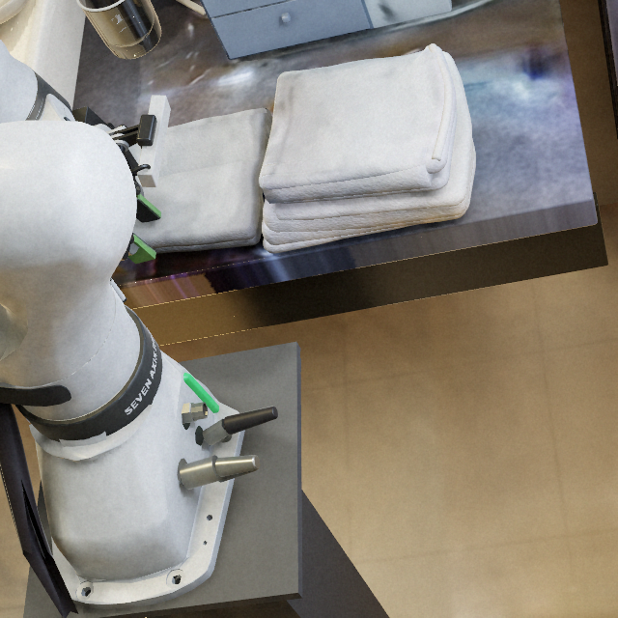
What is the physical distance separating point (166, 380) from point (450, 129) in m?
0.332

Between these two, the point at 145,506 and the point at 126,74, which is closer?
the point at 145,506

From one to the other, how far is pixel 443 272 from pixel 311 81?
23.3 centimetres

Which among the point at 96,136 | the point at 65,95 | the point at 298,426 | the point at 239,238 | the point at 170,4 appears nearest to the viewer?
the point at 96,136

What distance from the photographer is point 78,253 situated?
2.551 feet

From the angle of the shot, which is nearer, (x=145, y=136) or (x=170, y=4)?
(x=145, y=136)

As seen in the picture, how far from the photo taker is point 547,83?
3.991ft

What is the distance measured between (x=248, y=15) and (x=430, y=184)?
0.348 m

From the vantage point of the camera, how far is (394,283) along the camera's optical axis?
1.268 metres

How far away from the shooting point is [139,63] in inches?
55.72

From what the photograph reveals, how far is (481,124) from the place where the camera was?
47.73 inches

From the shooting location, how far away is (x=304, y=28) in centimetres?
132.3

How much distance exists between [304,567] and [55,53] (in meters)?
0.598

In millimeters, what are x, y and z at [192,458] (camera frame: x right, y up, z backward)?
(-96, -124, -1030)

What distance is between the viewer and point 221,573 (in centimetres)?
100.5

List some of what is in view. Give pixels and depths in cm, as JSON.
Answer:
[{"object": "towel", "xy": [341, 127], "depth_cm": 113.5}]

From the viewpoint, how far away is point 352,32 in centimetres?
133.4

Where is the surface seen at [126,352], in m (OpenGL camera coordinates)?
(-0.140, -0.034, -0.954)
